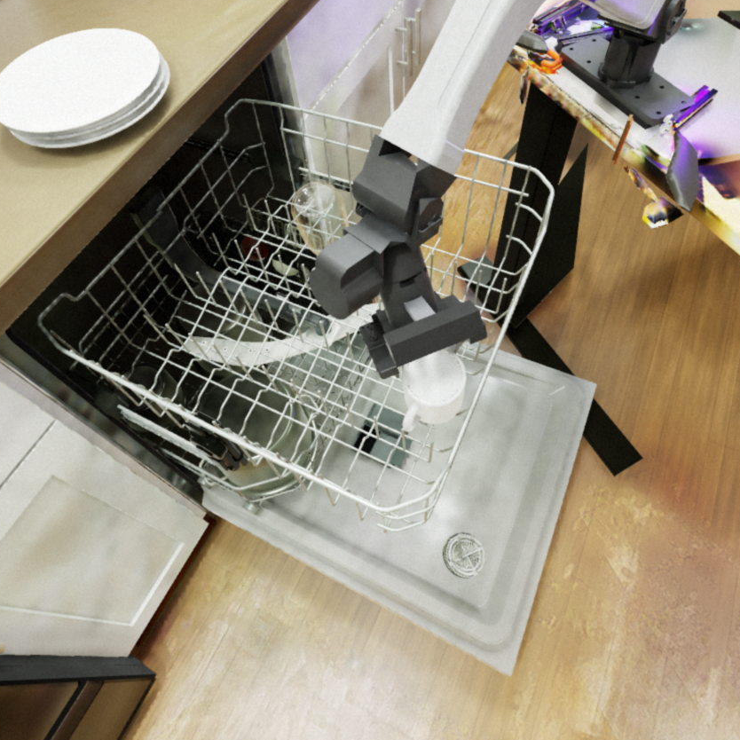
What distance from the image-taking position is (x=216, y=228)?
127.8 cm

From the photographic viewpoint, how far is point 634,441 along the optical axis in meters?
1.32

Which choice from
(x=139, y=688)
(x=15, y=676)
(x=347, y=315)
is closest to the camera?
(x=347, y=315)

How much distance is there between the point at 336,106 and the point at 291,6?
27.4 centimetres

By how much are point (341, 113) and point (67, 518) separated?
0.88 meters

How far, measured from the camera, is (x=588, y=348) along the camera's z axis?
1.45 meters

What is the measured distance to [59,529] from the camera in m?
0.76

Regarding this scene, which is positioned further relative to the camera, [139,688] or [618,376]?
[618,376]

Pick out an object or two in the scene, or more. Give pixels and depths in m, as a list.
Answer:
- cupboard door (82,548): 0.824 m
- white mug (445,371): 0.654 m
- dishwasher rack (208,440): 0.611 m
- white plate (39,82): 0.601 m

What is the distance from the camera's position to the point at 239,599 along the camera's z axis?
3.979 feet

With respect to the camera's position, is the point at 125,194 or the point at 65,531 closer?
the point at 125,194

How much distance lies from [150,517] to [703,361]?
1.36 meters

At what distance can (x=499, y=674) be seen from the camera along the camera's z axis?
1.12m

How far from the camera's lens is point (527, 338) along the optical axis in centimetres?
143.8

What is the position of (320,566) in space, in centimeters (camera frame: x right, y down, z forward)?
(-9.8, 37.0, 104.2)

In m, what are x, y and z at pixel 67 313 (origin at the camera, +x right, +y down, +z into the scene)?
(-0.754, -0.146, 1.261)

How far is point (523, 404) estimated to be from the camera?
116.4cm

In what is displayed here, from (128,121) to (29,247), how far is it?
7.22 inches
